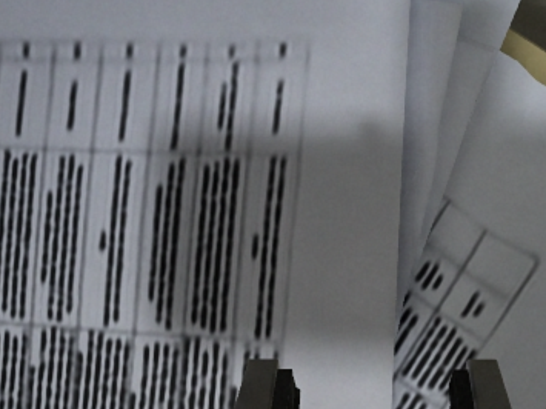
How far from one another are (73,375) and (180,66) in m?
0.10

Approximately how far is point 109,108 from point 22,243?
51 millimetres

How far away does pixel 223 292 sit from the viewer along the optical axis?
10.46 inches

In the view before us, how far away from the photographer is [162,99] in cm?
28.0

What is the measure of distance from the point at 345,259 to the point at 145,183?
6.7cm

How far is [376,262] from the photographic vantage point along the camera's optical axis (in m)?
0.26

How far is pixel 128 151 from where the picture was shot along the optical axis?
0.28 metres

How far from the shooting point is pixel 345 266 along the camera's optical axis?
0.851 feet

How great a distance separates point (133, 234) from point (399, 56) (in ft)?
0.32

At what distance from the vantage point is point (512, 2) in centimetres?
27.5

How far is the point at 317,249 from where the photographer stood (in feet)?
0.86

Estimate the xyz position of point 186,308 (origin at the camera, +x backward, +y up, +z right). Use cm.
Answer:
(-26.7, -3.2, -2.6)

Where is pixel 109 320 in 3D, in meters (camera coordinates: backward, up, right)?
(-0.272, -0.036, -0.050)

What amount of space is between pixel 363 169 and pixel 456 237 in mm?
37

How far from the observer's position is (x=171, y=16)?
0.28m

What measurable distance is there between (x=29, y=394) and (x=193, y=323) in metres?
0.06

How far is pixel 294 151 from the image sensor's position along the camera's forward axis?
0.27 meters

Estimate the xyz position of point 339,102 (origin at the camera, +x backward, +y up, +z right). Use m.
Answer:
(-0.268, 0.031, 0.020)
